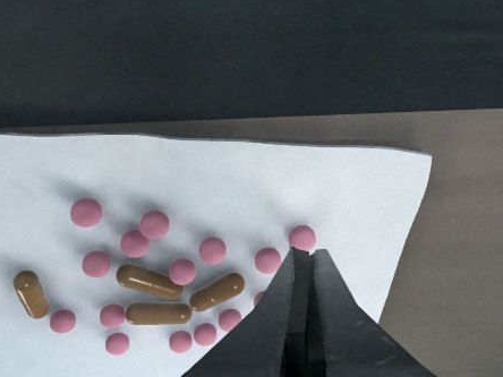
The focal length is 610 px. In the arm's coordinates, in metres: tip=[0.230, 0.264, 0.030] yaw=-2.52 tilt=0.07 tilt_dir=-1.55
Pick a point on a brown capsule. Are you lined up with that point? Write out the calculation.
Brown capsule: pixel (134, 277)
Spot straight below the gripper: (301, 168)
Gap right in the image ≈ -0.050 m
Gap up in the image ≈ -0.038 m
Image right, in the arm's axes = (cos(yaw), sin(yaw)) = (cos(-2.52), sin(-2.52)) = (-0.813, -0.582)
Image up, in the arm's axes = (-sin(yaw), cos(yaw)) = (0.582, -0.813)
Move = gap right × image right + gap up × image up = -0.050 × (-0.813, -0.582) + (-0.038) × (0.582, -0.813) = (0.019, 0.060) m
New position = tip + move = (0.230, 0.264) + (0.019, 0.060) = (0.249, 0.324) m
Distance to move = √(0.019² + 0.060²) = 0.063 m
Lined up (within 0.02 m)? 0.063 ≥ 0.02, so no
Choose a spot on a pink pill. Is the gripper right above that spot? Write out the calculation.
Pink pill: pixel (88, 219)
Spot straight below the gripper: (301, 168)
Gap right in the image ≈ -0.056 m
Gap up in the image ≈ -0.009 m
Image right, in the arm's axes = (cos(yaw), sin(yaw)) = (cos(-2.52), sin(-2.52)) = (-0.813, -0.582)
Image up, in the arm's axes = (-sin(yaw), cos(yaw)) = (0.582, -0.813)
Move = gap right × image right + gap up × image up = -0.056 × (-0.813, -0.582) + (-0.009) × (0.582, -0.813) = (0.040, 0.040) m
New position = tip + move = (0.230, 0.264) + (0.040, 0.040) = (0.270, 0.304) m
Distance to move = √(0.040² + 0.040²) = 0.057 m
Lined up (within 0.02 m)? 0.057 ≥ 0.02, so no
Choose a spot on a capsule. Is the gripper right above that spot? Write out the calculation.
Capsule: pixel (168, 316)
Spot straight below the gripper: (301, 168)
Gap right in the image ≈ -0.044 m
Gap up in the image ≈ -0.060 m
Image right, in the arm's axes = (cos(yaw), sin(yaw)) = (cos(-2.52), sin(-2.52)) = (-0.813, -0.582)
Image up, in the arm's axes = (-sin(yaw), cos(yaw)) = (0.582, -0.813)
Move = gap right × image right + gap up × image up = -0.044 × (-0.813, -0.582) + (-0.060) × (0.582, -0.813) = (0.001, 0.074) m
New position = tip + move = (0.230, 0.264) + (0.001, 0.074) = (0.231, 0.338) m
Distance to move = √(0.001² + 0.074²) = 0.074 m
Lined up (within 0.02 m)? 0.074 ≥ 0.02, so no
